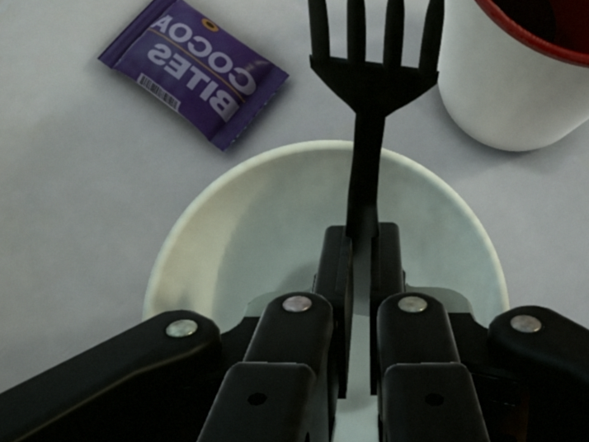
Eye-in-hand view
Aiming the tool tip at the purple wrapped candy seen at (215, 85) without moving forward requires 63 millimeters left and 16 millimeters up.
